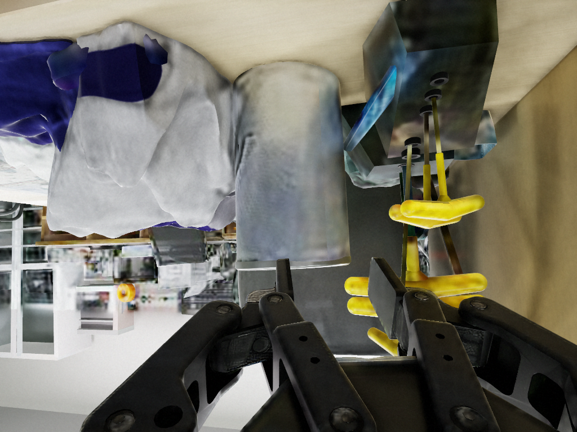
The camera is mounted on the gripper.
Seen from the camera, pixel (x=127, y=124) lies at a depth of 21 centimetres.
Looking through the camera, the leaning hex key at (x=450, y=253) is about 38 centimetres away.
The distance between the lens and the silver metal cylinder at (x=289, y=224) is 24 centimetres.
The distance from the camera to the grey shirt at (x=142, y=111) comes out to 21 centimetres.
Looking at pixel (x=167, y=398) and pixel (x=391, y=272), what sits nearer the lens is pixel (x=167, y=398).
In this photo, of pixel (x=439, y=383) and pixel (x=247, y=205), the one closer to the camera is pixel (x=439, y=383).
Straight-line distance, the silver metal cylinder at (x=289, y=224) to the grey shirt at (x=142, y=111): 12 centimetres.
